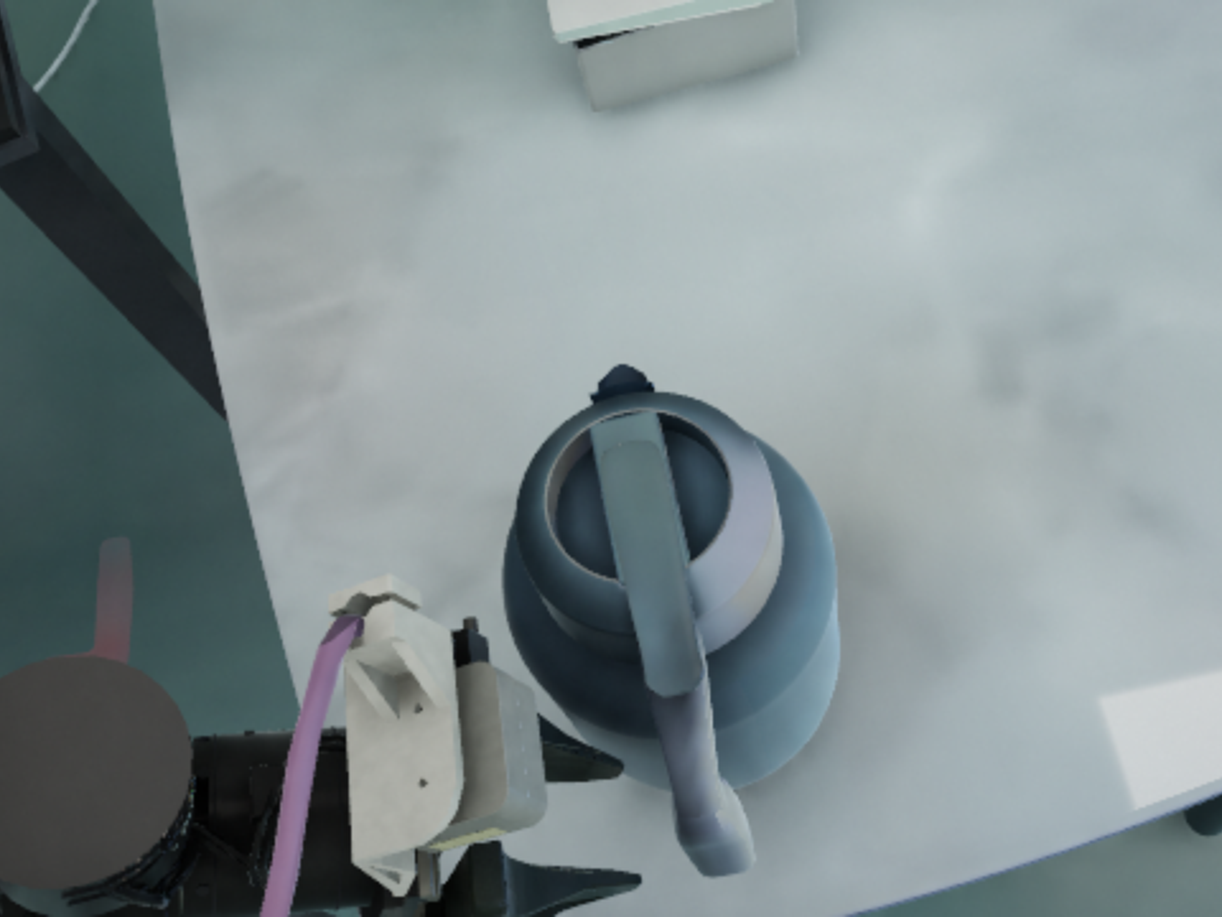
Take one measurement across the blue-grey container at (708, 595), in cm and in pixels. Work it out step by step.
Actual size ~ 13.1 cm
Endpoints: (568, 718), (817, 500)
Size in the image = sqrt((817 - 568)**2 + (718 - 500)**2) = 331 px
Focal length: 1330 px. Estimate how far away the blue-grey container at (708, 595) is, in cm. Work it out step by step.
Distance = focal length * actual size / size in the image = 1330 * 13.1 / 331 = 52.6 cm
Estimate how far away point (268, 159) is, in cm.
85.5
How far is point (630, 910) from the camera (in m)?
0.63
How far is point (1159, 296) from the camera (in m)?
0.73
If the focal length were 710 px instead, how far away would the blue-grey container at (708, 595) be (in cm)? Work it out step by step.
Distance = focal length * actual size / size in the image = 710 * 13.1 / 331 = 28.1 cm
